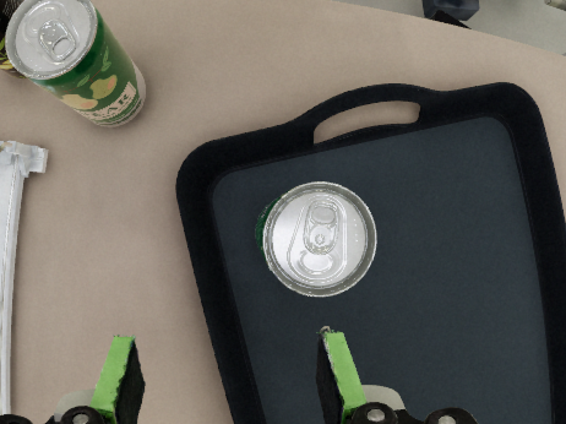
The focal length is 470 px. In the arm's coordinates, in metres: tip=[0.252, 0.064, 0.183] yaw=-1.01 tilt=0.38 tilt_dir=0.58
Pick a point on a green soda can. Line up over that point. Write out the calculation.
Green soda can: at (69, 70)
Spot straight below the gripper: (236, 286)
Gap right in the image ≈ -0.078 m
Gap up in the image ≈ 0.121 m
Image right, in the arm's axes = (cos(yaw), sin(yaw)) = (cos(-1.01), sin(-1.01)) = (0.532, -0.847)
Image up, in the arm's axes = (-sin(yaw), cos(yaw)) = (0.847, 0.532)
Move = gap right × image right + gap up × image up = -0.078 × (0.532, -0.847) + 0.121 × (0.847, 0.532) = (0.061, 0.130) m
Goal = tip + move = (0.252, 0.064) + (0.061, 0.130) = (0.313, 0.194) m
Length of the move = √(0.061² + 0.130²) = 0.144 m
Lined up before moving (within 0.02 m)? 0.144 ≥ 0.02, so no
